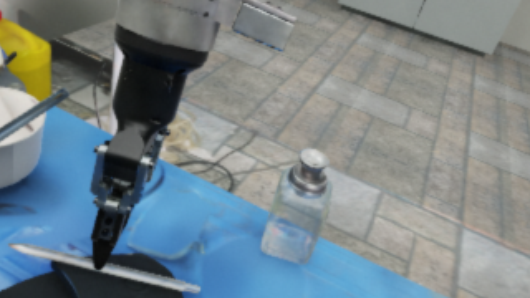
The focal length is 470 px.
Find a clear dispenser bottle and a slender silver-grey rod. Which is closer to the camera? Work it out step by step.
Clear dispenser bottle: pixel (282, 230), depth ≈ 46.2 cm
Slender silver-grey rod: pixel (53, 254), depth ≈ 39.2 cm
Depths: 39.2 < 46.2
Closer to the camera: slender silver-grey rod
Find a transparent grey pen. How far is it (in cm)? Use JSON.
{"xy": [50, 105], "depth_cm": 48.0}
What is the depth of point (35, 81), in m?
1.223
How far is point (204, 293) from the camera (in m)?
0.432
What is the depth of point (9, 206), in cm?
46.1
